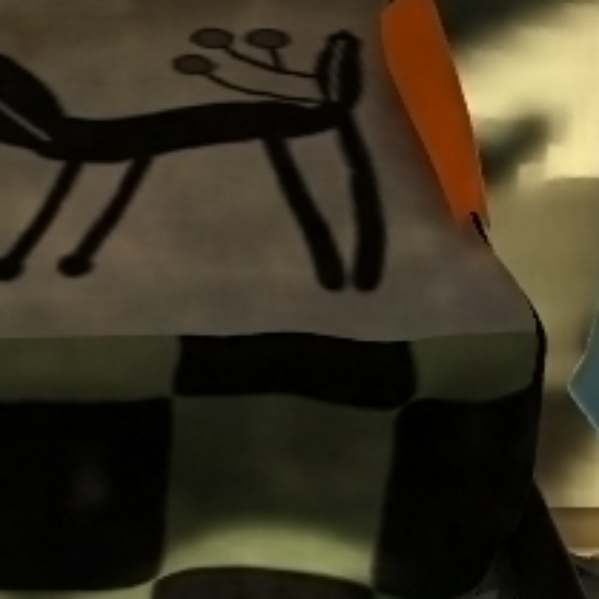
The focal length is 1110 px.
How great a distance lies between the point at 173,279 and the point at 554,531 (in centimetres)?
5.0

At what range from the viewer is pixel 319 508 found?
0.390ft

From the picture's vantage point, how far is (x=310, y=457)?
0.377 feet

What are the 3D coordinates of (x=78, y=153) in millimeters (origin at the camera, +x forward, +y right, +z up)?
(124, -25, 16)

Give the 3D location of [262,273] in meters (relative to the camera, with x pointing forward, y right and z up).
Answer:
(0.112, -0.004, 0.003)

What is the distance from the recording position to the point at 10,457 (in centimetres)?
11.1

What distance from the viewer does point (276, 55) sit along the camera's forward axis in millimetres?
142

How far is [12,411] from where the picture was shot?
0.355 feet

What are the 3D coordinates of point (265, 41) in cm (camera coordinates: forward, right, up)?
(14.6, -0.4, 3.4)

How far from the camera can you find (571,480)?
0.251m

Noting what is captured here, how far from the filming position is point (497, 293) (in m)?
0.112

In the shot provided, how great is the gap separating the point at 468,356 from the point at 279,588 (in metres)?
0.036

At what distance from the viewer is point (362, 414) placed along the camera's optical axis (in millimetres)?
112

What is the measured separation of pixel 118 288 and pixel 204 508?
2.5 cm

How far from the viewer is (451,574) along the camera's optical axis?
0.406 feet
